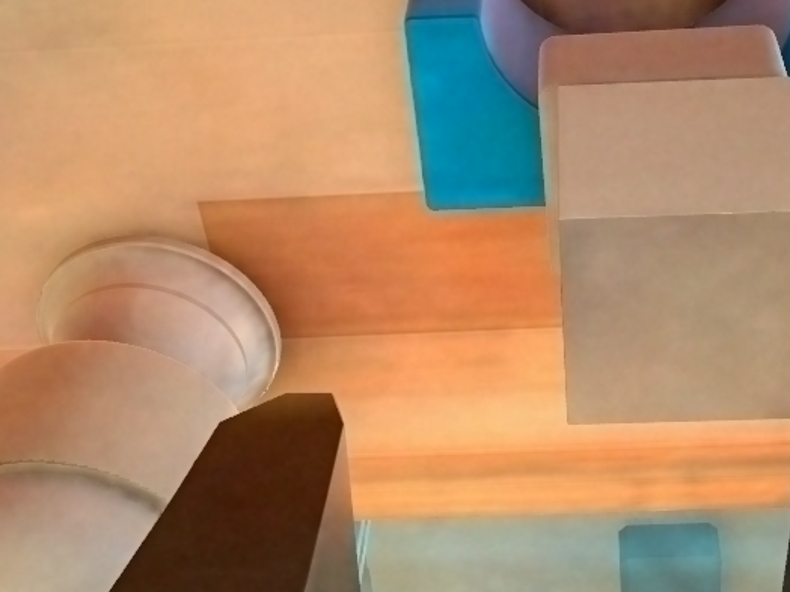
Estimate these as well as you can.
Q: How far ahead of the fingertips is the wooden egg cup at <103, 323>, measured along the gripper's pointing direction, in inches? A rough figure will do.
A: Something like 3in.
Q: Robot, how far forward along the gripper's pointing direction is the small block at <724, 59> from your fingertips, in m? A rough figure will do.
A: Roughly 0.05m.
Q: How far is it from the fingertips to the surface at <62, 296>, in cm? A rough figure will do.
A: The fingertips are 13cm from the surface at <62, 296>.
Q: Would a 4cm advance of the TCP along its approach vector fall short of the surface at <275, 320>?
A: yes
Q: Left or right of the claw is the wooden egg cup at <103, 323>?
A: Left, I think.
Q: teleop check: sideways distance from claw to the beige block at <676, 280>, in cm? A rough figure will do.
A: Something like 1cm to the right.
